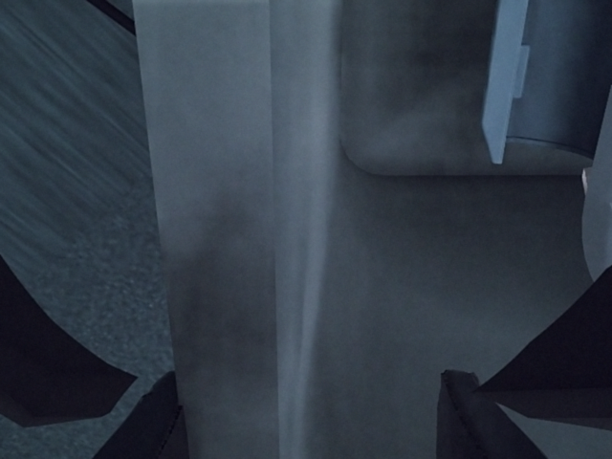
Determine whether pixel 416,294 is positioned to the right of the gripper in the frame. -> yes
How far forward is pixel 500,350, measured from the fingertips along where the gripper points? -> 63 mm.
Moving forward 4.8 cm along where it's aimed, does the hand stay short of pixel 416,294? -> yes
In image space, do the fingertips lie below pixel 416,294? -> Yes.
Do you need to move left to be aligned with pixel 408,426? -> no
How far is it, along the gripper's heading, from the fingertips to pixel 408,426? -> Roughly 37 mm ahead of the tips.
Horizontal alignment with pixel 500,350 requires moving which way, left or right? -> I'd say right.
